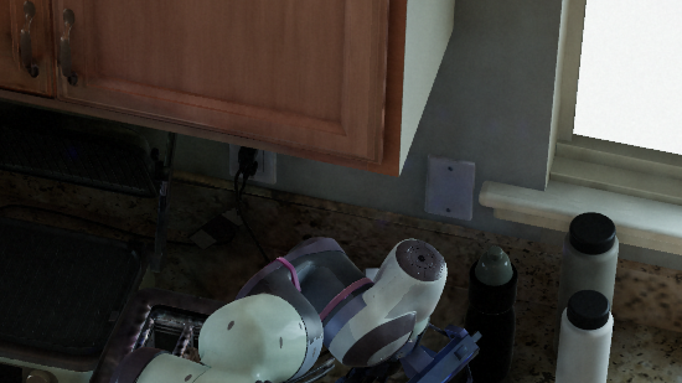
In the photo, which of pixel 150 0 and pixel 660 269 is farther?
pixel 660 269

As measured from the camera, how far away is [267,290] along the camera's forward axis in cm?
386.6

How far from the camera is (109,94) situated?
13.477 ft

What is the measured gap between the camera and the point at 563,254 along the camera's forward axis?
4.389 meters

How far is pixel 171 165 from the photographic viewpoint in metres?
4.493

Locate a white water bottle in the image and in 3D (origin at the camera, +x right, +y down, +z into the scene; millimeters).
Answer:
[590, 348], at (337, 212, 4318)

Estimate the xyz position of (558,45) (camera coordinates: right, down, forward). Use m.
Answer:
(0.291, -0.196, 4.284)

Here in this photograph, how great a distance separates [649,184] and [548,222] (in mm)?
150

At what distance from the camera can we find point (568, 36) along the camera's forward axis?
4.359 m

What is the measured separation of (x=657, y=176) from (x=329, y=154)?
602 mm

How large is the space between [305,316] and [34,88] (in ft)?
1.801

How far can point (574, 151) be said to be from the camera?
4.488 metres

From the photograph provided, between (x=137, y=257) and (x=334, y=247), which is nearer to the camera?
(x=334, y=247)

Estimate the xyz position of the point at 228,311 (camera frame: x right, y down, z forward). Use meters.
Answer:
(-0.131, 0.141, 3.747)

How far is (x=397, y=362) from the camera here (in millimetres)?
4187

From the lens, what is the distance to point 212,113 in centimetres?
408.2

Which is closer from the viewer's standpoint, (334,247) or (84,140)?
(334,247)

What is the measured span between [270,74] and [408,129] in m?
0.201
